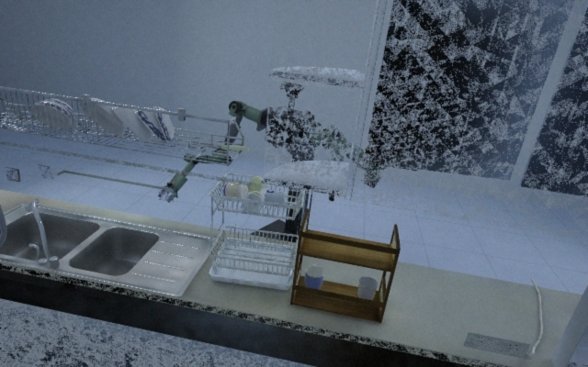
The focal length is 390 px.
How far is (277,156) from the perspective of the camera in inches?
51.82

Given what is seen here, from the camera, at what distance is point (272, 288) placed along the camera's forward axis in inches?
69.55

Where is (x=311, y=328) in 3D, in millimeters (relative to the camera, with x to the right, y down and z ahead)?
(74, 595, 1584)

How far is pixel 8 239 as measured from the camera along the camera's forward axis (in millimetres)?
2043

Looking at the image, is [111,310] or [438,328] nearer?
[438,328]

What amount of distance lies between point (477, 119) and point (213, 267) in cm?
129.6

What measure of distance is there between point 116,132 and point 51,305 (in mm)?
946

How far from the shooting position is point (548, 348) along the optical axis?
5.259 ft

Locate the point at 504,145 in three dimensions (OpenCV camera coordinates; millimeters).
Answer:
(832, -151, 1521)

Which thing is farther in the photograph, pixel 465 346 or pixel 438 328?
pixel 438 328

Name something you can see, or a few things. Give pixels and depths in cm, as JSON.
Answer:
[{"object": "white mug", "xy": [365, 291], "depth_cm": 169.3}, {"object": "metal wire rack", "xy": [87, 101], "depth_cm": 135.6}, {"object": "thin rectangular panel", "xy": [500, 345], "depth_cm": 146.3}, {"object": "steel sink", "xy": [164, 257], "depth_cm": 191.3}]

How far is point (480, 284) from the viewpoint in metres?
1.957

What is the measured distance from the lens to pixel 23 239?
2.138 meters

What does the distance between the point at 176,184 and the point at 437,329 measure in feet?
5.669

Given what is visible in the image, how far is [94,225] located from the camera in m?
2.137

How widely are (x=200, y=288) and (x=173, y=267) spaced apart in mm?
216

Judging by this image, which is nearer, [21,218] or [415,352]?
[415,352]

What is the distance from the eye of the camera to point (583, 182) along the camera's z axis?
147.8 cm
